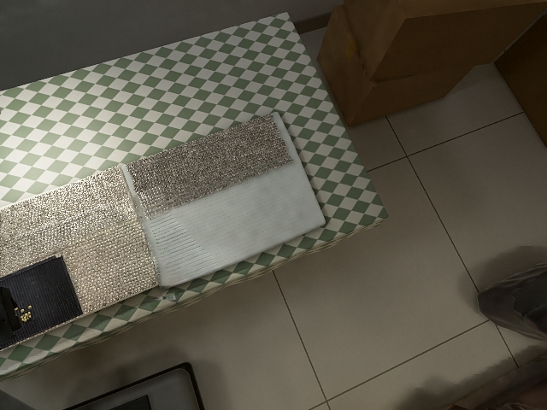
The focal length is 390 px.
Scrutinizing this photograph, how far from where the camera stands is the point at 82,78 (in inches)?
39.19

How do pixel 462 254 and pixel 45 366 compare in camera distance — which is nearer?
pixel 45 366

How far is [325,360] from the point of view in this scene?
1551 millimetres

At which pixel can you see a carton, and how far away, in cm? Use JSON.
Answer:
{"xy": [368, 102], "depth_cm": 165.0}

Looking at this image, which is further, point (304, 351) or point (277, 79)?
point (304, 351)

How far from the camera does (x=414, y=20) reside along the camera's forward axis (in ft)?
4.006

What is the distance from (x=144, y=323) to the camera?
1522 mm

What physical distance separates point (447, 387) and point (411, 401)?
0.163 meters

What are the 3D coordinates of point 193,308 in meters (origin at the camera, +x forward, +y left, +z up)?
(1.555, 0.321, -0.417)

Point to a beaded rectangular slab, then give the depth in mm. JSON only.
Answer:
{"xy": [112, 248], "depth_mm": 867}

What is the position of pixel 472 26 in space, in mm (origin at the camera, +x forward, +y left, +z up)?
(1323, -679, 609)

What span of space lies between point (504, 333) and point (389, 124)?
1.055 metres

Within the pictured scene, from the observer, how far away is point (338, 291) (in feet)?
5.351

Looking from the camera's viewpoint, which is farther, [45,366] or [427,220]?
[427,220]

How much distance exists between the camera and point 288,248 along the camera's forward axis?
92.8 centimetres

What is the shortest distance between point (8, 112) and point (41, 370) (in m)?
1.000

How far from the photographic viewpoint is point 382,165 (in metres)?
1.810

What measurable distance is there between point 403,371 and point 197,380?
823 mm

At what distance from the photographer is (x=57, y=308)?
816 mm

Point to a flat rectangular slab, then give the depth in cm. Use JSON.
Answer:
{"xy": [221, 181], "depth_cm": 93.7}
